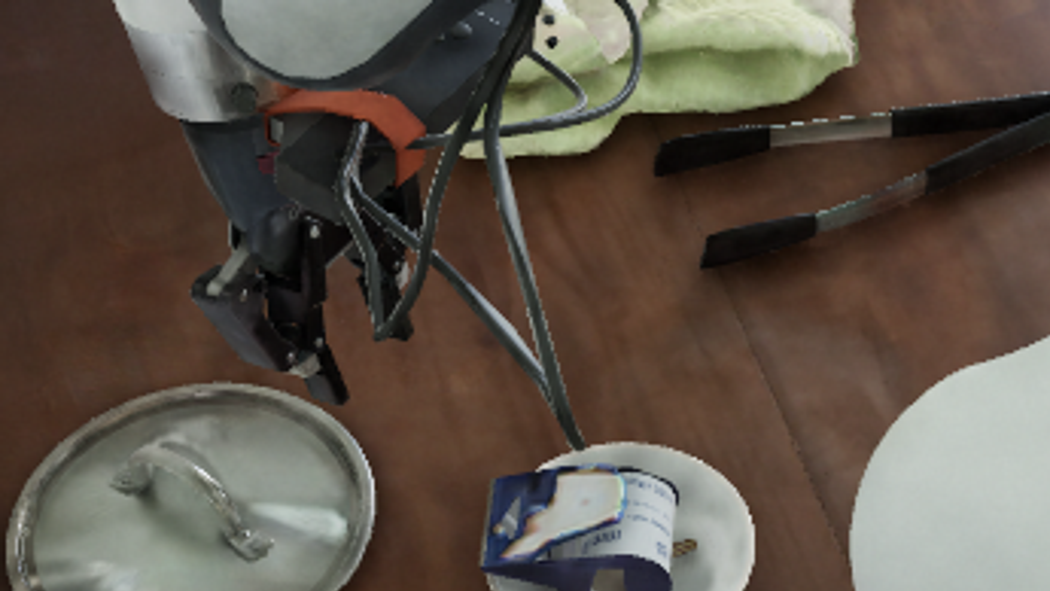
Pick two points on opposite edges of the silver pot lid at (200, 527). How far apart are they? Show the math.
True size ~ 19.2 cm
Edges: (9, 527), (374, 527)
Size in the image = 374 - 9 = 365 px
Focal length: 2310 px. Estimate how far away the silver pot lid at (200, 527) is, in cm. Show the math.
Depth = focal length * true size / size in the image = 2310 * 19.2 / 365 = 121.5 cm
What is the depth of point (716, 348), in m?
1.304
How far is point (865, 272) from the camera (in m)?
1.343
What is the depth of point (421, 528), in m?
1.222
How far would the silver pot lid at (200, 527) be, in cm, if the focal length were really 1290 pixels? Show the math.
Depth = focal length * true size / size in the image = 1290 * 19.2 / 365 = 67.9 cm
